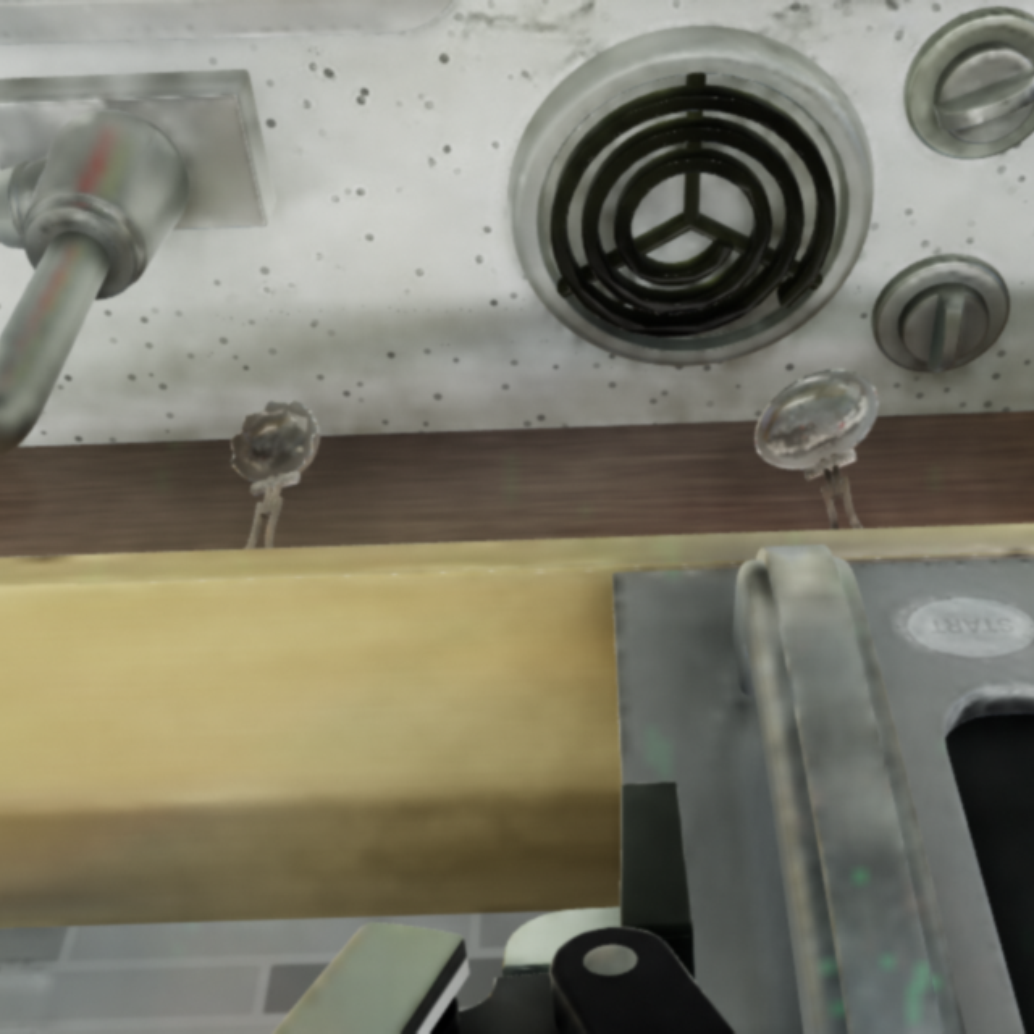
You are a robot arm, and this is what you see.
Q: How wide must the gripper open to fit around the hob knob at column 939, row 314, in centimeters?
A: 4 cm
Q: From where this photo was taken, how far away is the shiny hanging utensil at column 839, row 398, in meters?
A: 0.46 m
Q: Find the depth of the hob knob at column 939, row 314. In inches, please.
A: 20 in
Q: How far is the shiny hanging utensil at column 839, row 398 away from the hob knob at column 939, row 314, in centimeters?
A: 7 cm
